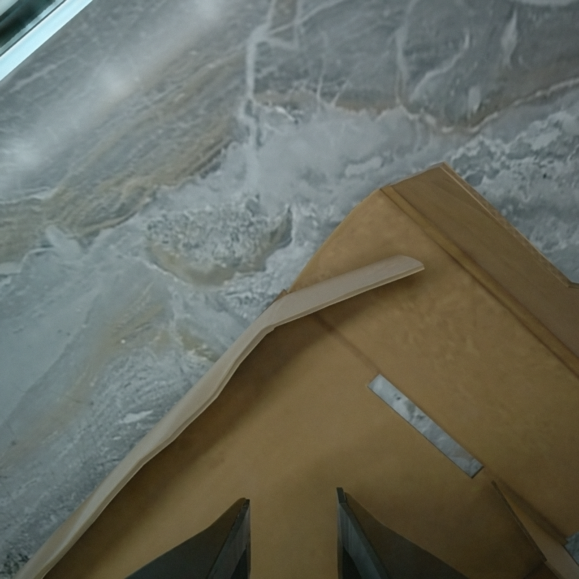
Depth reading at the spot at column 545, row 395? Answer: 0.193 m
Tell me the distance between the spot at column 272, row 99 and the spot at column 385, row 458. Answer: 0.142 m
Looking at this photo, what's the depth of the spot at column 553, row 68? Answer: 0.174 m
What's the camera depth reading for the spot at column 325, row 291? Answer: 0.160 m
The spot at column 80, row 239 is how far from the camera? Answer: 0.185 m
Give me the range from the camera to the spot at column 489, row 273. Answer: 0.179 m
